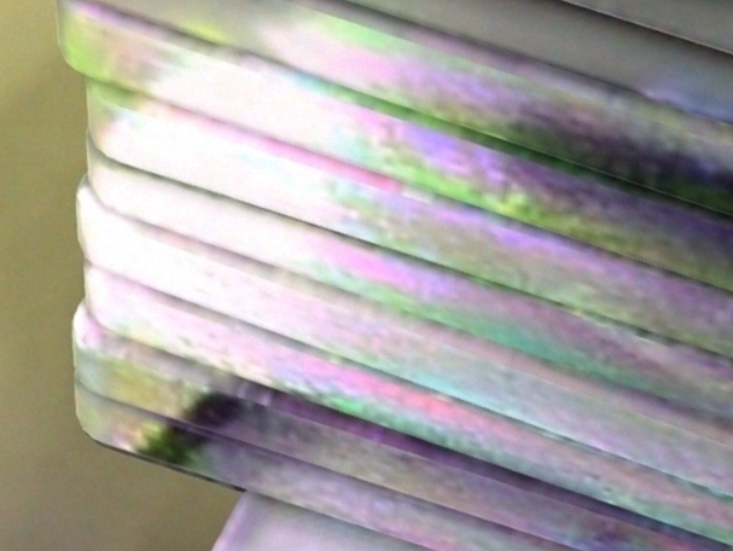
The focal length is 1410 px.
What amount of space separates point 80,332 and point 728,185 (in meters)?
0.166

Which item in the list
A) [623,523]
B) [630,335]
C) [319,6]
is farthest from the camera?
[623,523]

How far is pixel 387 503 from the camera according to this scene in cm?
35.0

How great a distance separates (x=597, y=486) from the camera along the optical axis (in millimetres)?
326

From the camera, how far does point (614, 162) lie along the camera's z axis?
0.272 metres

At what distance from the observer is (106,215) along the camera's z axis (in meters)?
0.331

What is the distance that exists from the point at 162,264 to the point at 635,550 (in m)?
0.130

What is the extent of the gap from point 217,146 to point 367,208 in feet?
0.115

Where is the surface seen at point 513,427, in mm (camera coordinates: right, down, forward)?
(34, 35, 324)

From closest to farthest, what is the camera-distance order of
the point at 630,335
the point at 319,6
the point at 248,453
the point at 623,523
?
the point at 319,6
the point at 630,335
the point at 623,523
the point at 248,453

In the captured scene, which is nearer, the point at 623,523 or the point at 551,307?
the point at 551,307

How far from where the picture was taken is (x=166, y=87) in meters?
0.302

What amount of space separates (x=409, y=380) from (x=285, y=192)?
0.054 metres

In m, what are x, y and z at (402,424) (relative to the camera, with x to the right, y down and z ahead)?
(0.009, 0.035, 0.335)

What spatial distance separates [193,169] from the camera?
1.016ft

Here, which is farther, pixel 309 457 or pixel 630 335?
pixel 309 457

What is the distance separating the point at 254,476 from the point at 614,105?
14.5 centimetres

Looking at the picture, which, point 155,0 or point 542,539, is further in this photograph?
point 542,539

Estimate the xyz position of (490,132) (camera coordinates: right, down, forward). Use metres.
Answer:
(0.025, -0.028, 0.280)

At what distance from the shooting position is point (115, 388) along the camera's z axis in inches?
13.91

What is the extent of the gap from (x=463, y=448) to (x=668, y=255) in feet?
0.257

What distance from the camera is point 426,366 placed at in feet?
1.051

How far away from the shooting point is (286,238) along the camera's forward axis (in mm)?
316
